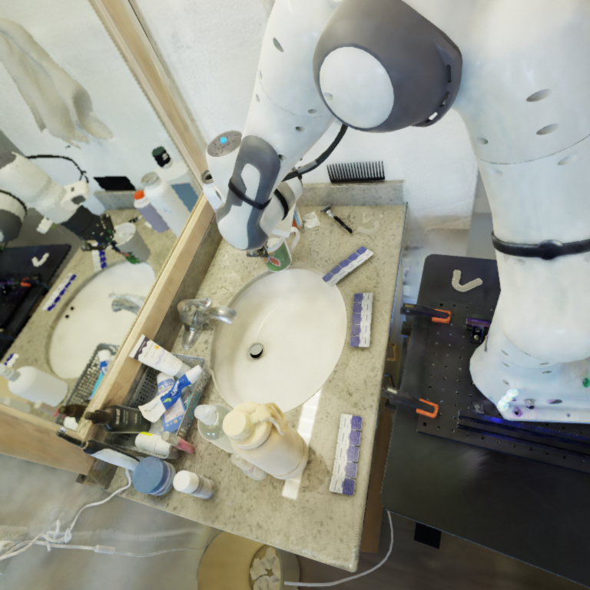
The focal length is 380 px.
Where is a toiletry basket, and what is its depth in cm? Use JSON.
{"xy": [205, 377], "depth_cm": 90.5}
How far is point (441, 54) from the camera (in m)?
0.278
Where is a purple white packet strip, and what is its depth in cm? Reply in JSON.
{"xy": [350, 471], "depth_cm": 72.9}
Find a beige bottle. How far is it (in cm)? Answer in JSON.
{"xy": [294, 450], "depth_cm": 68.4}
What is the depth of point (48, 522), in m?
0.734
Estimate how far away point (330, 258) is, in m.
1.043
